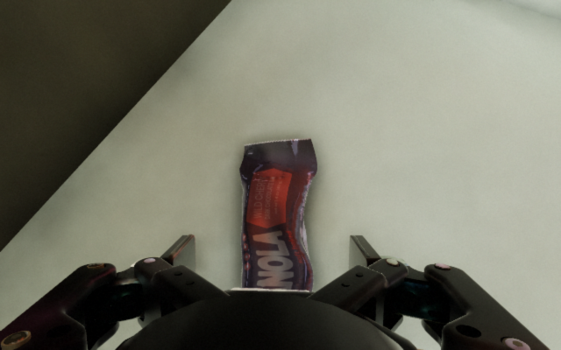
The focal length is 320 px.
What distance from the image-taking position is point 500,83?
0.883 ft

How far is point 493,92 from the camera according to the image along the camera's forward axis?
0.870ft

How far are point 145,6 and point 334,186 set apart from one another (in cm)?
18.5

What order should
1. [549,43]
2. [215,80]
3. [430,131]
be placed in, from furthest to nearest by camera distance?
[549,43], [215,80], [430,131]

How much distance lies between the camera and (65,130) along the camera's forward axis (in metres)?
0.210

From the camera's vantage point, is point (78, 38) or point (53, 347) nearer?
point (53, 347)

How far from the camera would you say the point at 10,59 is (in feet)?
0.534

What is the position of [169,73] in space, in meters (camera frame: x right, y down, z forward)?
(-0.095, -0.087, 0.272)

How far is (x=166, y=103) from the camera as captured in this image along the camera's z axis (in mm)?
259

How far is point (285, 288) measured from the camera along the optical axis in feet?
0.602

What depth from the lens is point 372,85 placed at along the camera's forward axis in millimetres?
268

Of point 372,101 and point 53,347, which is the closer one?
point 53,347

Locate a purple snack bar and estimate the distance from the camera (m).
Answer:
(265, 227), 0.198 m

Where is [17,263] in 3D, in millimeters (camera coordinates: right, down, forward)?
(-171, 58, 205)

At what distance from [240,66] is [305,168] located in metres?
0.117

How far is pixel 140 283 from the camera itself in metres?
0.125

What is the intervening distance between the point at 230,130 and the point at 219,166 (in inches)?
1.26

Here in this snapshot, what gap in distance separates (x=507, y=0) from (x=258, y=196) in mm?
318
